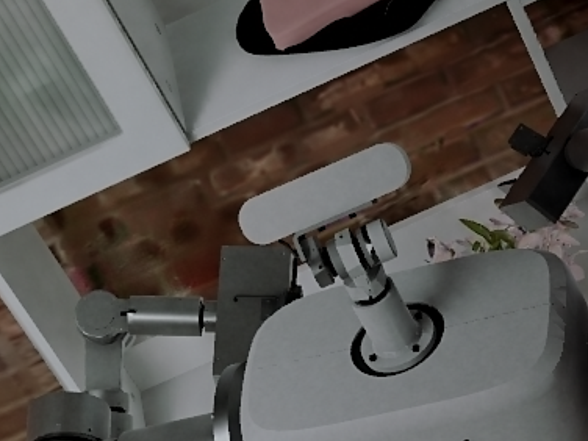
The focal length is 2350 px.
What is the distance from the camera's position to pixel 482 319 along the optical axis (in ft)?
6.918

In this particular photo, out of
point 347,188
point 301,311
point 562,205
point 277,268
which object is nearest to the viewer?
point 347,188

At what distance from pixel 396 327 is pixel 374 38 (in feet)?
2.343

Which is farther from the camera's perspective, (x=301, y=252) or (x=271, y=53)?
(x=271, y=53)

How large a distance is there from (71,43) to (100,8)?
2.18 inches

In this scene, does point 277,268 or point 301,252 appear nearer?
point 301,252

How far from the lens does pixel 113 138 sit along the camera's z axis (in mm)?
2744

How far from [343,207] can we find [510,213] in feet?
1.968

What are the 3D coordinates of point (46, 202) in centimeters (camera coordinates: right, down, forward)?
(-29.4, -2.1, 278.4)

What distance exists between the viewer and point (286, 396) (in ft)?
7.026

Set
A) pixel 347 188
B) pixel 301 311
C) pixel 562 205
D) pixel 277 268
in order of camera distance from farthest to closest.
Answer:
pixel 277 268
pixel 562 205
pixel 301 311
pixel 347 188

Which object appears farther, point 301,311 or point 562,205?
point 562,205

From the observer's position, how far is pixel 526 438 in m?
2.068

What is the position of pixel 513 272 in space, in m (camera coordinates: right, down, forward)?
(0.200, 0.048, 2.138)

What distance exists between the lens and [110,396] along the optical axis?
2.740 m

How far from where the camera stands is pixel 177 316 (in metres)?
2.726

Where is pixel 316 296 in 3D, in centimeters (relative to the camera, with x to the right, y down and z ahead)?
(2.1, 7.2, 222.8)

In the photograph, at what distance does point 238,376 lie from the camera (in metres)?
2.237

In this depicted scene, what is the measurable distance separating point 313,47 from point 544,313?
2.564 feet

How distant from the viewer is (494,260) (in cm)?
216.2

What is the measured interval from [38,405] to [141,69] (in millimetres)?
504

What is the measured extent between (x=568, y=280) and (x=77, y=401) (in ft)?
1.735

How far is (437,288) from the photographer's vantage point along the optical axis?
85.27 inches
